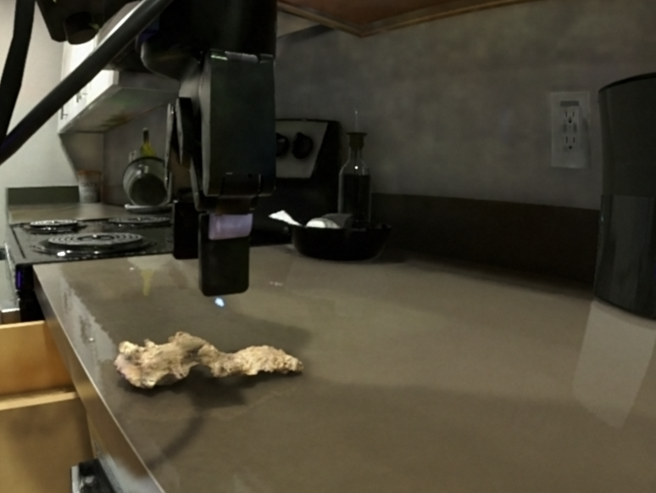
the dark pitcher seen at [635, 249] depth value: 38.1cm
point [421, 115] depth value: 77.4cm
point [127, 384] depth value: 21.7cm
